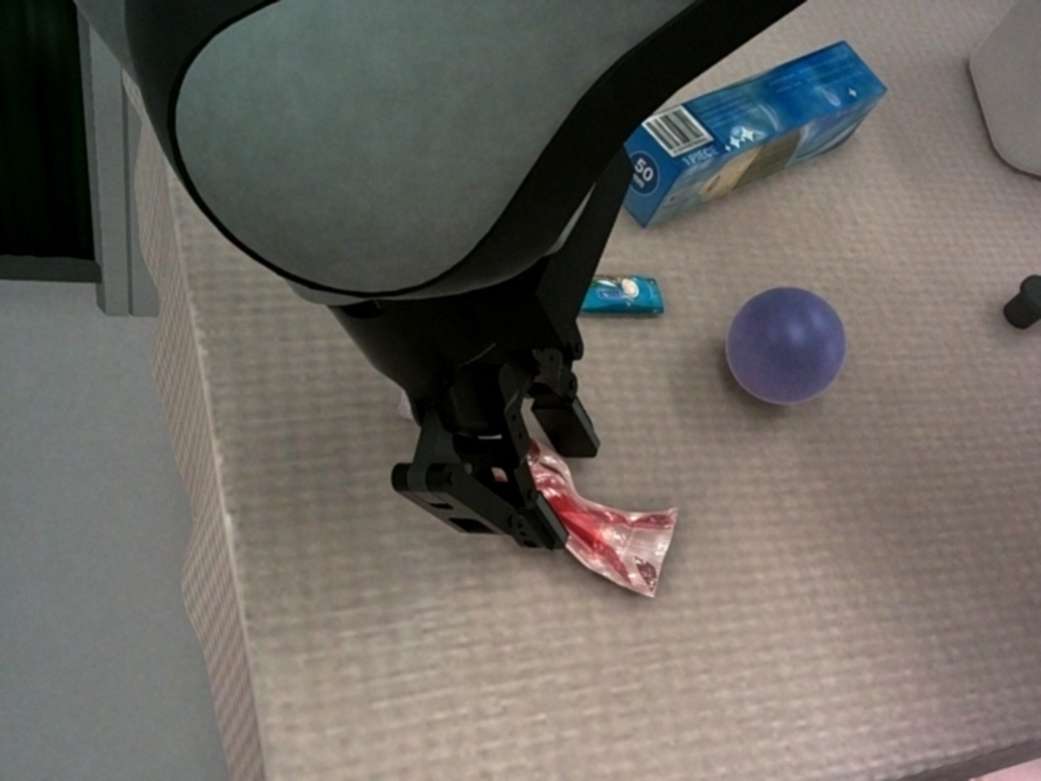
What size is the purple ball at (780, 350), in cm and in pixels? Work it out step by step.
True size ≈ 6.2 cm
Edges: (744, 387), (828, 303)
Size in the image = √((828 - 744)² + (387 - 303)²) = 119 px
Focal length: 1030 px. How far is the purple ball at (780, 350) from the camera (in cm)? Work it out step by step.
Distance = focal length × true size / size in the image = 1030 × 6.2 / 119 = 53.7 cm
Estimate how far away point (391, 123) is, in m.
0.187
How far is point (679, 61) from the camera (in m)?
0.181
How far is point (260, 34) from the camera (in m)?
0.183
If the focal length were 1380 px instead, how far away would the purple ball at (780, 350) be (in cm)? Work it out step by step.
Distance = focal length × true size / size in the image = 1380 × 6.2 / 119 = 71.9 cm
